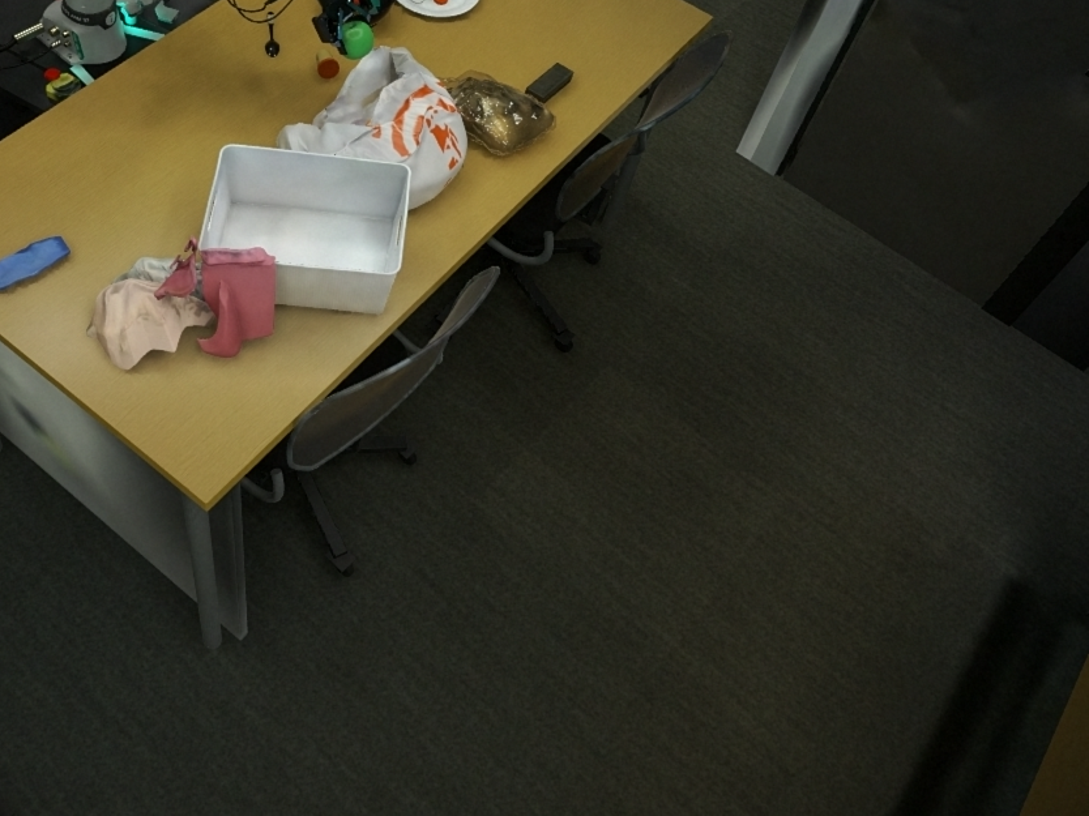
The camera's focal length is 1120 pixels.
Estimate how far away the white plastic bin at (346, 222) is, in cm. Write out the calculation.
Actual size ≈ 30.8 cm
Edge pixels: (294, 305), (311, 153)
Size in the image = √((311 - 294)² + (305 - 153)²) = 153 px
Depth = focal length · actual size / size in the image = 1120 · 30.8 / 153 = 225.5 cm
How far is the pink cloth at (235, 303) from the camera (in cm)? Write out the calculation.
Actual size ≈ 20.6 cm
Edge pixels: (235, 355), (237, 249)
Size in the image = √((237 - 235)² + (355 - 249)²) = 106 px
Depth = focal length · actual size / size in the image = 1120 · 20.6 / 106 = 217.7 cm
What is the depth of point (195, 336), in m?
2.13
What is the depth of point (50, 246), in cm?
219.0
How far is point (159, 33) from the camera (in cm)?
279.0
